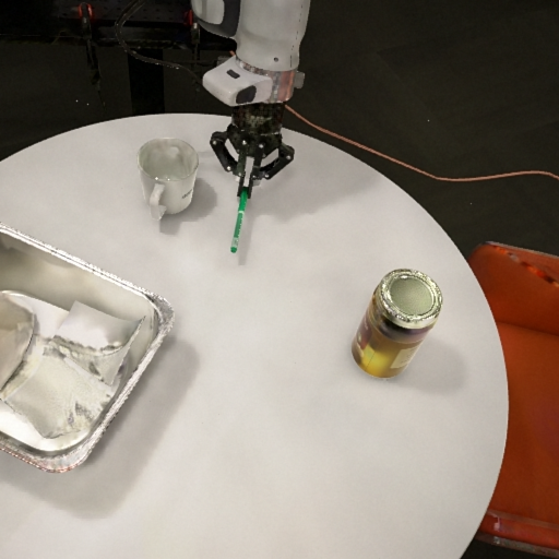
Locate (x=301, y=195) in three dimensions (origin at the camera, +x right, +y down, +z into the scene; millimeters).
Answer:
(38, -143, 1101)

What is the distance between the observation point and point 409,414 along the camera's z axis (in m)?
0.89

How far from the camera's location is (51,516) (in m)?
0.76

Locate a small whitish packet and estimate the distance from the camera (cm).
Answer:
[95,353], 84.3 cm

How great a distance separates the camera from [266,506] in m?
0.80

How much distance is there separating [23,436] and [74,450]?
137 millimetres

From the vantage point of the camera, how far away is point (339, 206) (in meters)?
1.10

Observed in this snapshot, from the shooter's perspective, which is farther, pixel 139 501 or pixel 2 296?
pixel 2 296

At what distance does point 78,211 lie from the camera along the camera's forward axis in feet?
3.34

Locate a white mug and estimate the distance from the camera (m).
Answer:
[167,173], 1.061 m

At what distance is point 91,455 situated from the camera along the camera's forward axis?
31.61 inches

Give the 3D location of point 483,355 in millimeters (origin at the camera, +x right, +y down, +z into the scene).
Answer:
(306, 114, 966)

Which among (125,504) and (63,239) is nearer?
(125,504)

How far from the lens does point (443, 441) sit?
34.54 inches

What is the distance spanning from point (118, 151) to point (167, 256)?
239 mm

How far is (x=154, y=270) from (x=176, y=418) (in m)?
0.24

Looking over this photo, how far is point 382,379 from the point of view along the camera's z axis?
92.0 cm

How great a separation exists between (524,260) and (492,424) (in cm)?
48.7

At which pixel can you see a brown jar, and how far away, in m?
(394, 342), 0.832 m

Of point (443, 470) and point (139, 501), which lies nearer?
point (139, 501)
